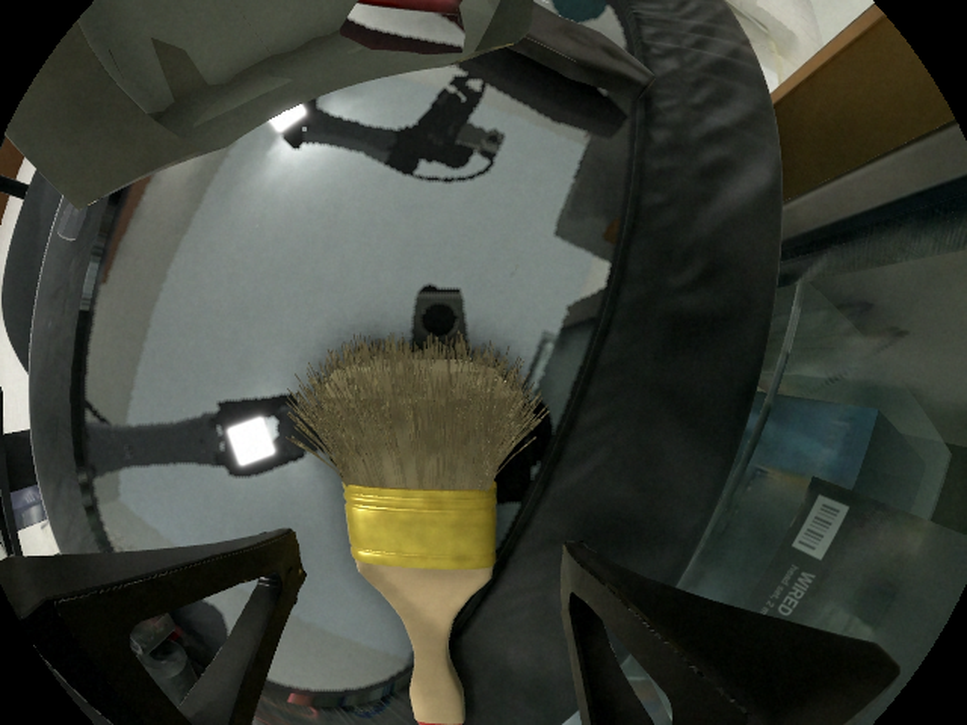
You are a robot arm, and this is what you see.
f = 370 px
What distance along the pointing axis separates the jaws from the wide paint brush at (431, 438) in centimeters? 1.7
What distance along the pointing axis separates the jaws from pixel (697, 76) in centimeters? 4.8
What distance along the pointing axis separates the jaws from pixel (605, 503) in centimeters? 3.0
What distance along the pointing axis separates the jaws from pixel (605, 462) in centimeters? 3.2
